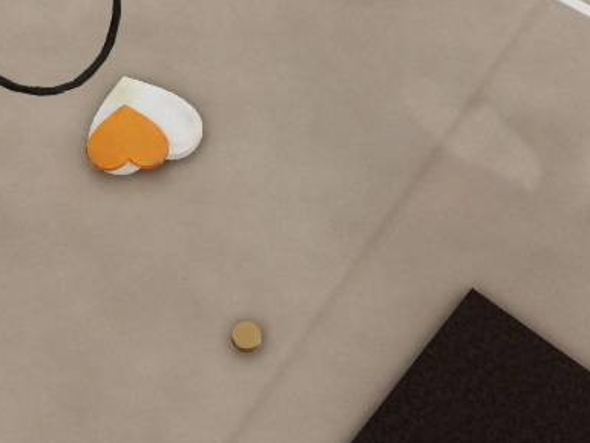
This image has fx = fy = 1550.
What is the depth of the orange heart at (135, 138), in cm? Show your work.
Real span ~ 5.3 cm
Edge pixels: (105, 170), (152, 122)
Span in pixels = sqrt((152 - 105)**2 + (170 - 122)**2) = 67 px
Depth = focal length * real span / span in pixels = 1550 * 5.3 / 67 = 122.6 cm
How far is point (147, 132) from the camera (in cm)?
115.9
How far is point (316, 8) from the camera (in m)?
1.239
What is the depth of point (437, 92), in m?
1.196
